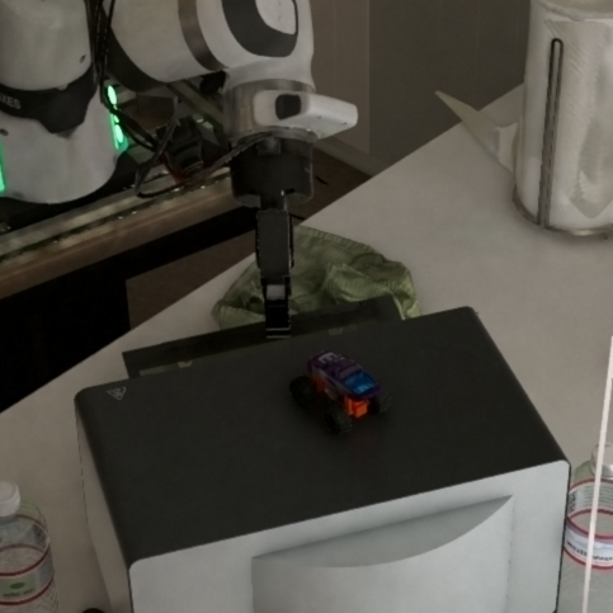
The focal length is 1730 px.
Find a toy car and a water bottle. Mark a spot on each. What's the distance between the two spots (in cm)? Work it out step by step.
Toy car: at (375, 396), depth ≈ 138.1 cm
Water bottle: at (14, 564), depth ≈ 136.4 cm
Offset in the image plane ≈ 31.4 cm
Depth offset = 138.1 - 136.4 = 1.7 cm
Distance = √(offset in the image plane² + depth offset²) = √(31.4² + 1.7²) = 31.4 cm
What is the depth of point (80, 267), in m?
1.953
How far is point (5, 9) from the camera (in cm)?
180.0
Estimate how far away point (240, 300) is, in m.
1.777
